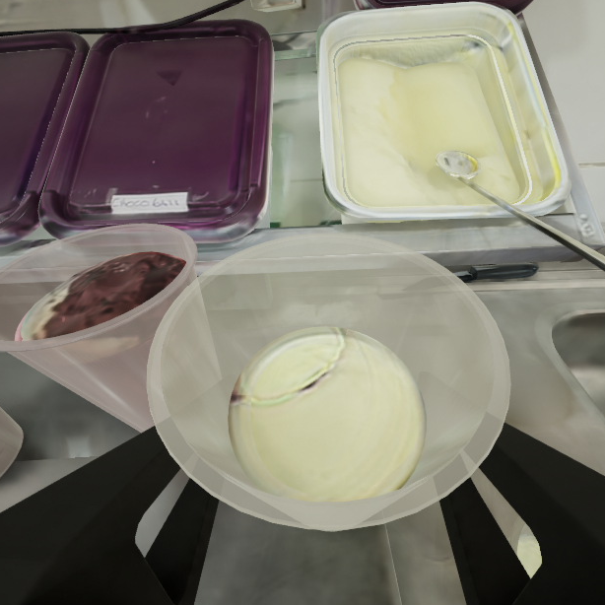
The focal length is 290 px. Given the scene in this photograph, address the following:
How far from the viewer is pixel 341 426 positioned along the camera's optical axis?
0.293 feet

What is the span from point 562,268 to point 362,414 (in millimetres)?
497

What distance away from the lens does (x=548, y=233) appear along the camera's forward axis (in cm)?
12.3

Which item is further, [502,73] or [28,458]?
[502,73]

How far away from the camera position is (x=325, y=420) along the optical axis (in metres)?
0.091

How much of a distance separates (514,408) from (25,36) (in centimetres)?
52.3

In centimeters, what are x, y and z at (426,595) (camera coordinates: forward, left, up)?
(19.7, -8.4, -20.0)

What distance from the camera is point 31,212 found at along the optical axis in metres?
0.172

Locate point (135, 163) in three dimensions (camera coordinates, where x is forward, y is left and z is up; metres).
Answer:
(0.177, 0.101, 0.084)

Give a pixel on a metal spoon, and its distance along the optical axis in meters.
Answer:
(466, 163), 0.187 meters

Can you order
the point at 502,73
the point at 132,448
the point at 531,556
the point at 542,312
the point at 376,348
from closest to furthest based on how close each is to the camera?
the point at 132,448 < the point at 376,348 < the point at 531,556 < the point at 502,73 < the point at 542,312

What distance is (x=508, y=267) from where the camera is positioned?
1.332 ft

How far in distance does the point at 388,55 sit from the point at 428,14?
32 mm

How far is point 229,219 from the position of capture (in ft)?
0.526

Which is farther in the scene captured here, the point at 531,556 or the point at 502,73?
the point at 502,73

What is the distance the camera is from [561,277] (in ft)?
1.353

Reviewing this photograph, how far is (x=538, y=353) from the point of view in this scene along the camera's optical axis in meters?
0.333
